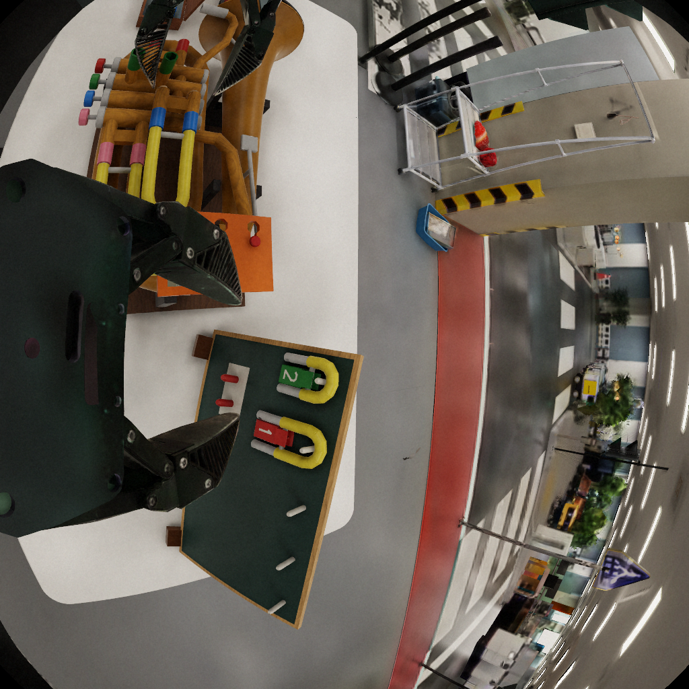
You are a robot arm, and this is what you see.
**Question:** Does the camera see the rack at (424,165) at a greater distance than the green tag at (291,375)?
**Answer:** yes

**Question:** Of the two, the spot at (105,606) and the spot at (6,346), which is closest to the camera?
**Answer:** the spot at (6,346)

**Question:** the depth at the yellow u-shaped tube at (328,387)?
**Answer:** 303 mm

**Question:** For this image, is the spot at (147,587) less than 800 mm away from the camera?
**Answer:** yes

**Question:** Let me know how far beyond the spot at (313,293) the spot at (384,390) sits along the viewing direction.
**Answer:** 1326 mm

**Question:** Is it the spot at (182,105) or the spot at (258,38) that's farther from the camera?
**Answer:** the spot at (182,105)

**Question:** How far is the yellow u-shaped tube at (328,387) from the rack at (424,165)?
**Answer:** 1878 mm

